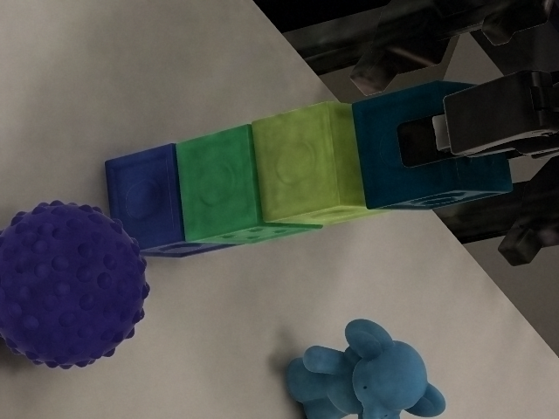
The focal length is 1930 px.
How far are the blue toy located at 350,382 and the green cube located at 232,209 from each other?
17.2 cm
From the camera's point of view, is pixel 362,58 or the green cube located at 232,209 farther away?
pixel 362,58
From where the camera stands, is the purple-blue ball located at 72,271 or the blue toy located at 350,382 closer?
the purple-blue ball
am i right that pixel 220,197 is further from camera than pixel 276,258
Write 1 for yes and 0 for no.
0
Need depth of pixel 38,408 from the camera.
100.7 cm
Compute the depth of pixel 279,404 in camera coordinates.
115.0 cm
